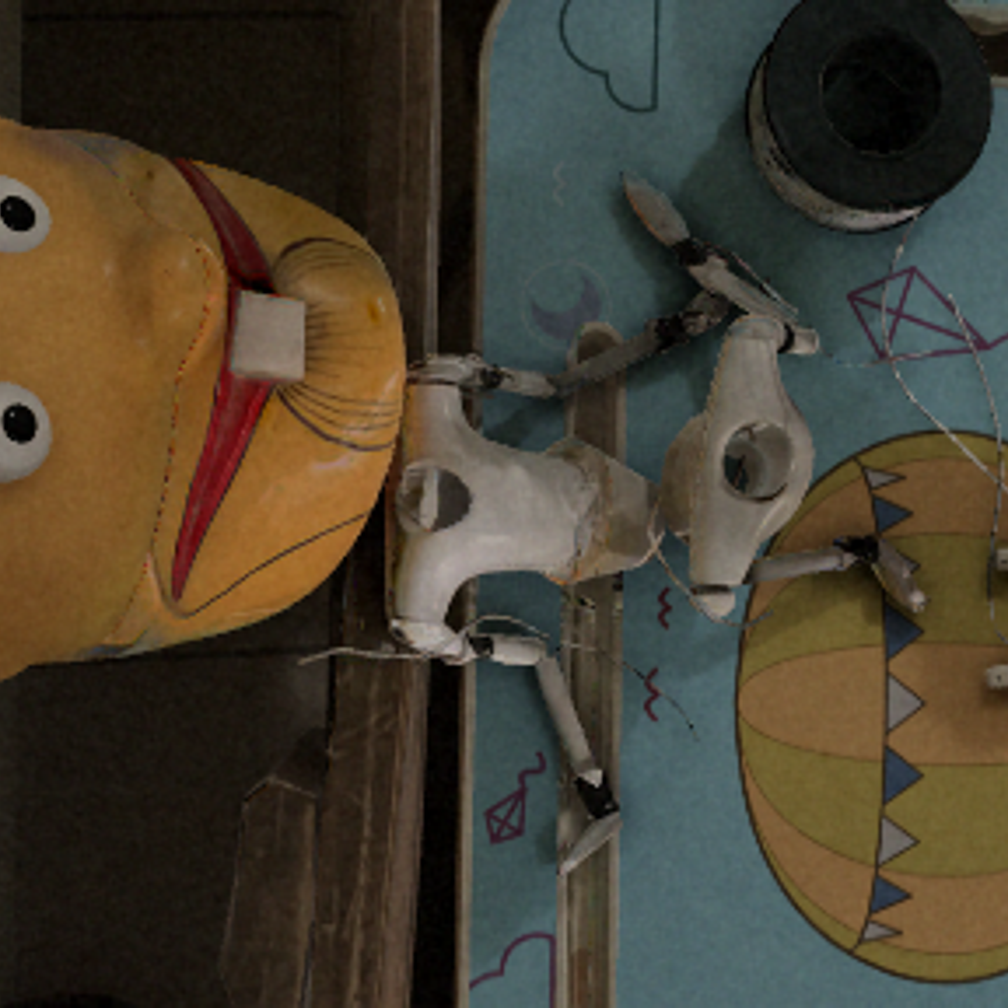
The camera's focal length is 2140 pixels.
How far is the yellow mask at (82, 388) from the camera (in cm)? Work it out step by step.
Real size ≈ 15.7 cm
Endpoints: (82, 130), (82, 661)
Apparent size = 661 - 130 = 531 px
Depth = focal length * real size / apparent size = 2140 * 15.7 / 531 = 63.3 cm
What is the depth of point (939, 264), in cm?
81.6
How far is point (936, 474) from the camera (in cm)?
80.9
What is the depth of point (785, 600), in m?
0.797
